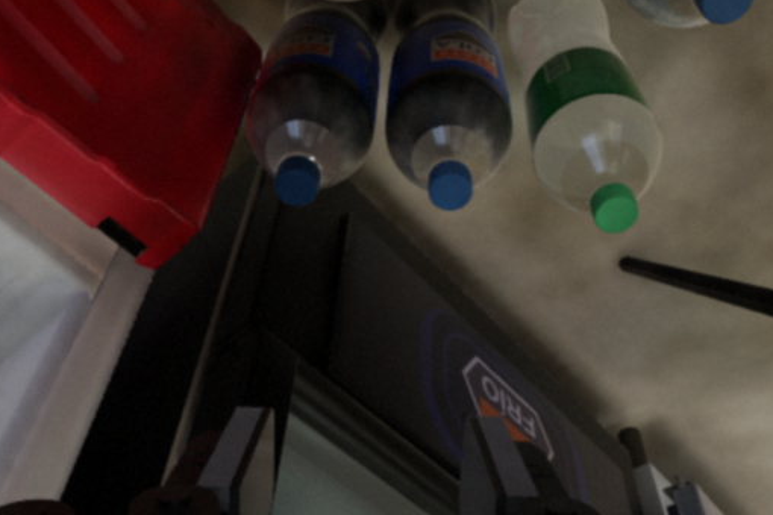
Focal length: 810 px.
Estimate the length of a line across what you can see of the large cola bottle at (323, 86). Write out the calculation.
True size ≈ 9.3 cm
Endpoints: (256, 79), (378, 93)
Size in pixels = sqrt((378 - 256)^2 + (93 - 79)^2) = 123 px
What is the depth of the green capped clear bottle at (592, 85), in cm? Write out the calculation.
True size ≈ 8.3 cm
Endpoints: (524, 109), (631, 73)
Size in pixels = sqrt((631 - 524)^2 + (109 - 73)^2) = 113 px
Distance = focal length * true size / size in pixels = 810 * 8.3 / 113 = 59.5 cm
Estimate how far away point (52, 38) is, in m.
0.494
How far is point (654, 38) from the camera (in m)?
0.810
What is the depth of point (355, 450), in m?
0.567
